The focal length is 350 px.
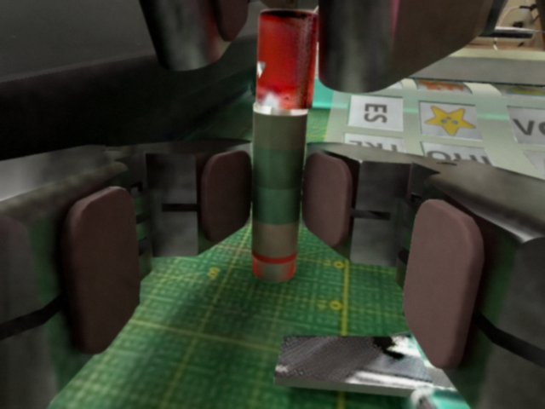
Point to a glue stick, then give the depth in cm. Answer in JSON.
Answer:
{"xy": [280, 182], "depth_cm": 12.5}

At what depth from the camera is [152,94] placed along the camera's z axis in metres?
0.18

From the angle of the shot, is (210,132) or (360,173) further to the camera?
(210,132)

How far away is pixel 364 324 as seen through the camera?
0.423ft

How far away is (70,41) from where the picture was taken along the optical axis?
0.498 feet

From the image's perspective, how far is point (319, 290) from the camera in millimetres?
144

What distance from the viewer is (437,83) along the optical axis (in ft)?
1.17

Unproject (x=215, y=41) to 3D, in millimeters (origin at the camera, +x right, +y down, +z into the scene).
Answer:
(-17, -50, 106)

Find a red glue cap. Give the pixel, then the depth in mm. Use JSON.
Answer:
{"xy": [291, 72], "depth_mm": 111}

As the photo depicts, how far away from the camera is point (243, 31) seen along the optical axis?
13.35 inches

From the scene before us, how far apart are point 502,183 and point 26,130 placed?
0.14 metres

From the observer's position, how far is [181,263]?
0.16m

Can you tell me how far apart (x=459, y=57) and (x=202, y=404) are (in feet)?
1.19

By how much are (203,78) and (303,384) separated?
0.21 m

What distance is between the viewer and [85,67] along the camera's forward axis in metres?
0.14

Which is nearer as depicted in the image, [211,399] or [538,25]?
[211,399]

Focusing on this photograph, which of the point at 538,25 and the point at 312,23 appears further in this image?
the point at 538,25

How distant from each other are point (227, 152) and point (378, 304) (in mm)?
83

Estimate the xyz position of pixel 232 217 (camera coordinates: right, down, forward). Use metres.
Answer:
(-0.014, 0.005, 0.125)
